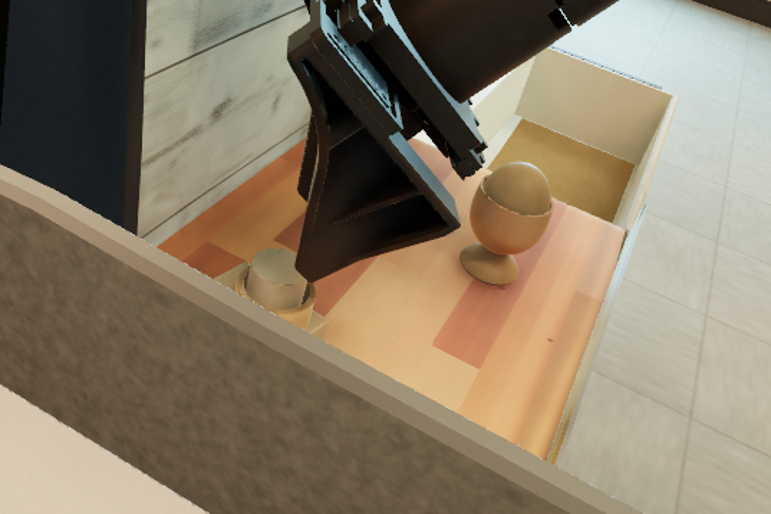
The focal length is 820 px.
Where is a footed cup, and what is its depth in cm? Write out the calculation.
Position in the image: (493, 257)
Edge pixels: (469, 221), (530, 247)
Size in the image = √((530 − 469)² + (247 − 221)²) = 66 px
Physical size ≈ 4.1 cm
Depth = focal length × physical size ÷ size in the image = 820 × 4.1 ÷ 66 = 50.9 cm
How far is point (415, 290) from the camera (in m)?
0.503
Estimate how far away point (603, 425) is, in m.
1.219
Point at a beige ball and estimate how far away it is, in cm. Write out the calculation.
Position in the image: (529, 193)
Edge pixels: (492, 173), (551, 202)
Size in the image = √((551 − 492)² + (202 − 173)²) = 66 px
Physical size ≈ 3.9 cm
Depth = focal length × physical size ÷ size in the image = 820 × 3.9 ÷ 66 = 48.5 cm
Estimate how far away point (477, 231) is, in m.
0.511
